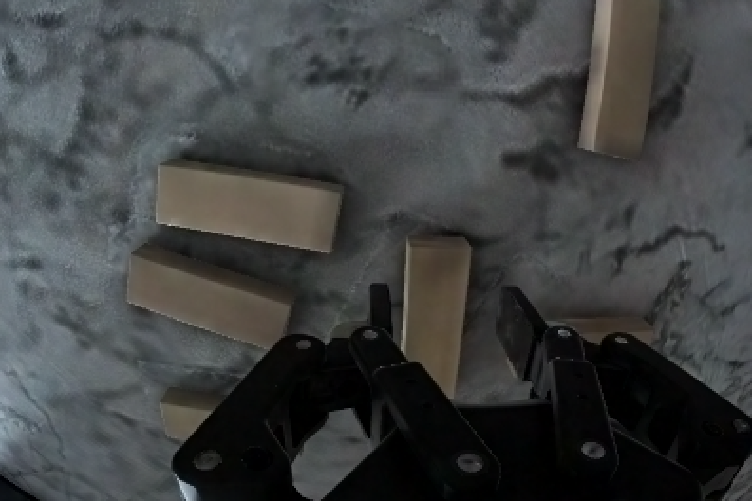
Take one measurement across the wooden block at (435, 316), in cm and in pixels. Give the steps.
True size ≈ 2.7 cm
Opposite edges: (403, 314), (465, 318)
Apparent size = sqrt((465 - 403)^2 + (318 - 314)^2) = 62 px
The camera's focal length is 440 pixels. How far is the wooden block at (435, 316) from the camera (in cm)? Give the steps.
Depth = focal length * true size / apparent size = 440 * 2.7 / 62 = 19.2 cm
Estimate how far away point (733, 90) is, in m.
0.163
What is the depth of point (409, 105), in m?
0.166
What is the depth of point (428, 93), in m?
0.165
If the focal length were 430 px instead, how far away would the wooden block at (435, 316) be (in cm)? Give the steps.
Depth = focal length * true size / apparent size = 430 * 2.7 / 62 = 18.7 cm
